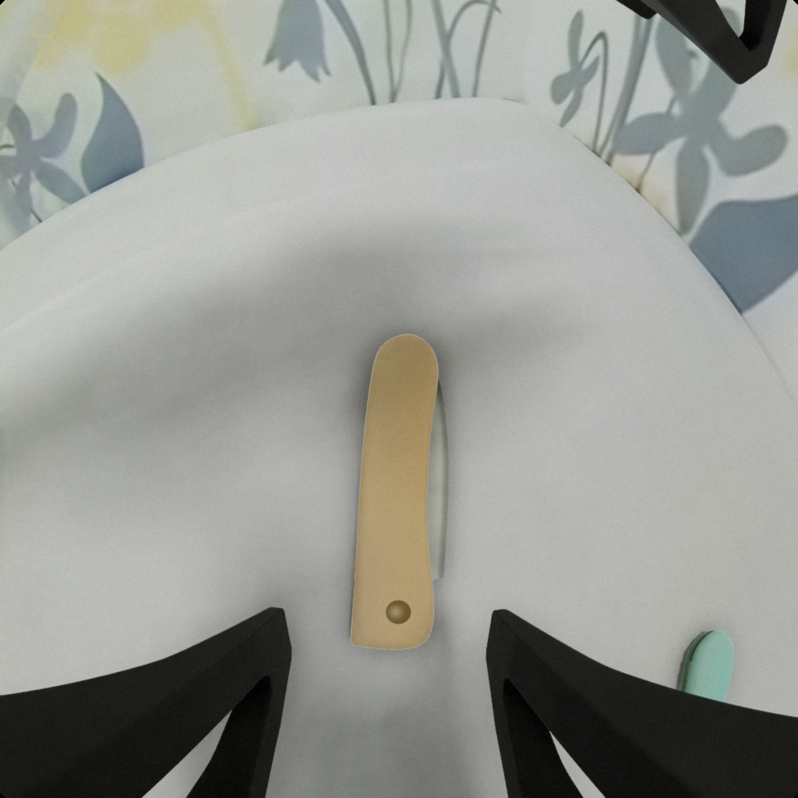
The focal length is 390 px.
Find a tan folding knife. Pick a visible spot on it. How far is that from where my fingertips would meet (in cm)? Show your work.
Where the fingertips would meet: at (388, 636), depth ≈ 6.9 cm
Tan folding knife: at (383, 619), depth ≈ 9.2 cm
Ahead = object depth − fingertip depth = 9.2 − 6.9 = 2.3 cm
Right of the fingertips ≈ -0.2 cm
Down from the fingertips ≈ 1.0 cm
Straight-line distance = √(ahead² + right² + down²) = √(2.3² + (-0.2)² + 1.0²) = 2.5 cm
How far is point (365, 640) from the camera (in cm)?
8.9
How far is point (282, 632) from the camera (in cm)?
6.5
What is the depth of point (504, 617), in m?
0.062
